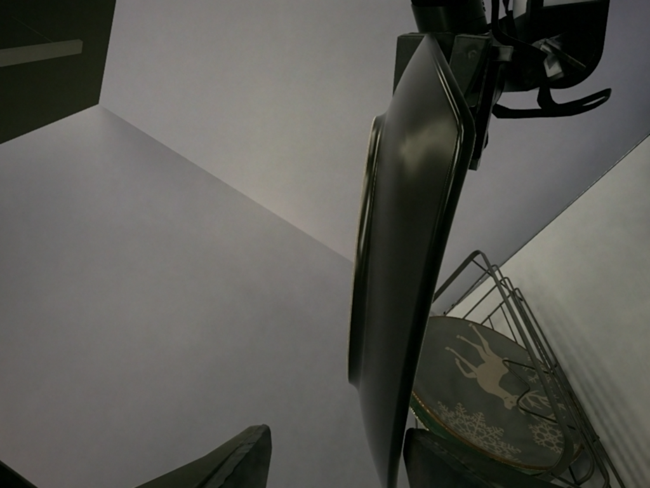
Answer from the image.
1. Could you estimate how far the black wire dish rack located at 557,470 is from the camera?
0.320m.
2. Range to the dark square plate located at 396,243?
0.106m.
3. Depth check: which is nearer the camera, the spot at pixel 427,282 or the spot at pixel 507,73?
The spot at pixel 427,282.
